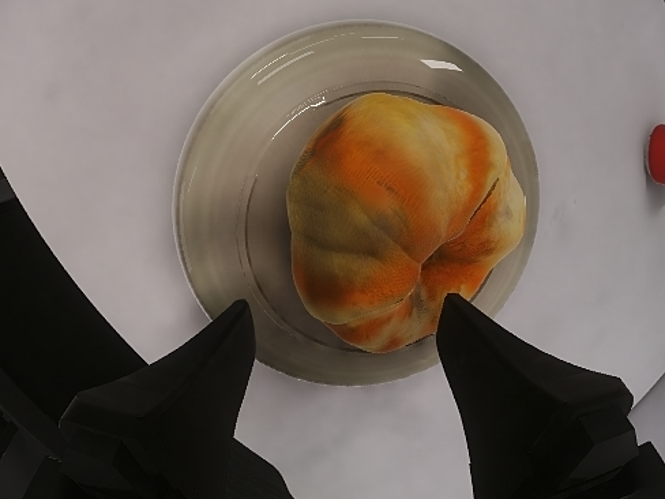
Need depth of the point at column 183, row 248 from the camera. Roughly is fine. Tell me briefly.

The camera sees the point at column 183, row 248 at a depth of 14 centimeters.

Does the point at column 277, row 135 appear closer to the camera than the point at column 500, row 461 in this picture? Yes or no?

no

Let me know the depth of the point at column 349, row 300. Roughly is fine. Tell me briefly.

The point at column 349, row 300 is at a depth of 11 centimeters.

Could you check if the point at column 147, row 49 is closer to the camera than 27 centimeters? Yes or no?

yes

